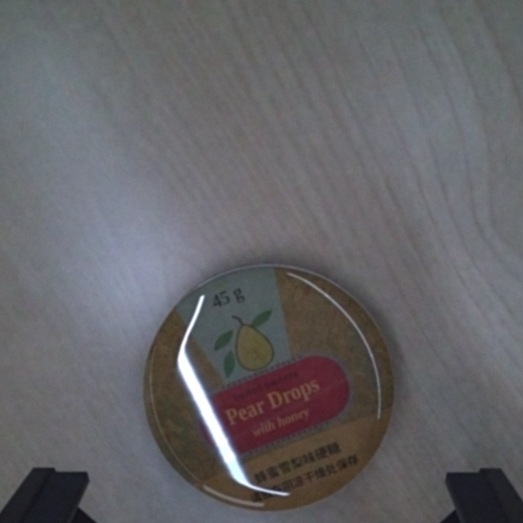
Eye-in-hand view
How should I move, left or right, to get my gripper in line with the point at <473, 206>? right
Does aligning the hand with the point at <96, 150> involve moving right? no
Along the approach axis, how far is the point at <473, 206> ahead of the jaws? approx. 5.4 cm
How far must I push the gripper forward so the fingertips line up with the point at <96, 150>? approx. 6.0 cm
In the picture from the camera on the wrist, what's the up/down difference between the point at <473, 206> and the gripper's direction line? 5.1 cm up
